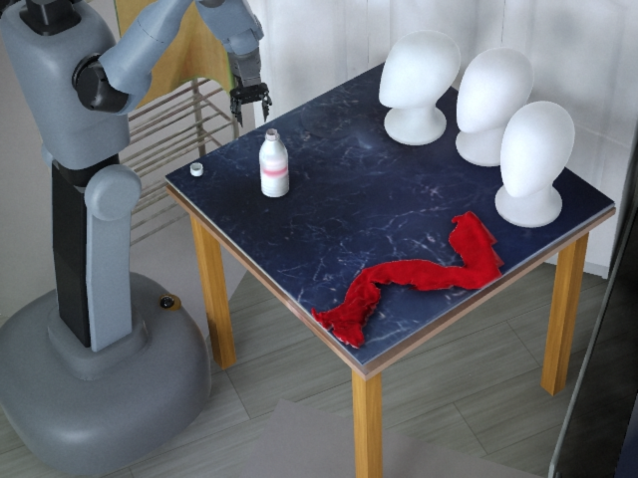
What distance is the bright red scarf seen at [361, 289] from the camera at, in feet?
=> 9.3 feet
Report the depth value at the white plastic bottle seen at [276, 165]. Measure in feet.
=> 9.9 feet
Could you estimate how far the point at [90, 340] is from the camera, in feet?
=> 10.8 feet
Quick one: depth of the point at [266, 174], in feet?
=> 10.0 feet
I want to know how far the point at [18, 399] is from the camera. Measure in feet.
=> 10.9 feet
